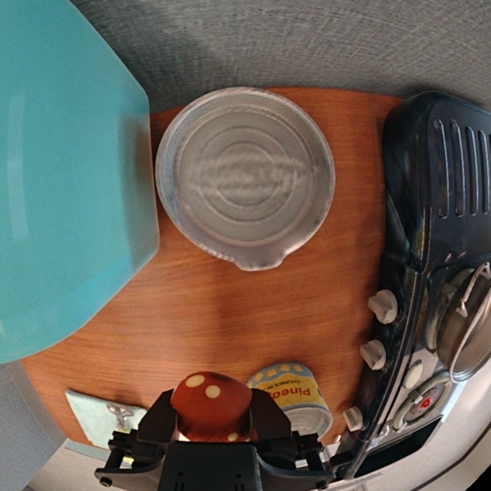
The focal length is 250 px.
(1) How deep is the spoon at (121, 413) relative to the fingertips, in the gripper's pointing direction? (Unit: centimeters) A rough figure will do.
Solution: Approx. 7 centimeters.
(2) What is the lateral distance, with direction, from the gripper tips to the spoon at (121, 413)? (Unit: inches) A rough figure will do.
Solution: Roughly 4 inches to the left for the spoon at (121, 413).
